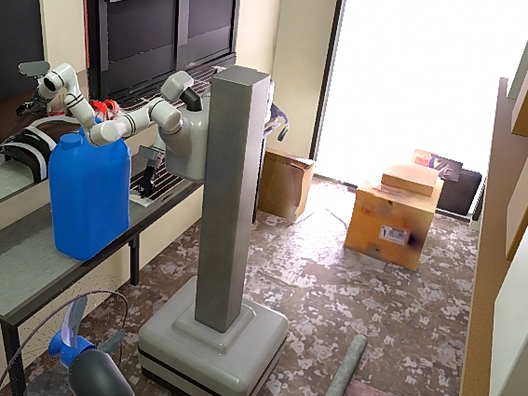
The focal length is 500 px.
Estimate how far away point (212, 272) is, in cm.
205.8
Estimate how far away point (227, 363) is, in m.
2.07
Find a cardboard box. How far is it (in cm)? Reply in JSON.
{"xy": [383, 234], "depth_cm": 320.4}
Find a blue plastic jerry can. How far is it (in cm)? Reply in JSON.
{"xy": [76, 190], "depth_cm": 167.8}
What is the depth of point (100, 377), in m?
1.15
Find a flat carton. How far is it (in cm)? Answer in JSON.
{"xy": [419, 178], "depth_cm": 320.5}
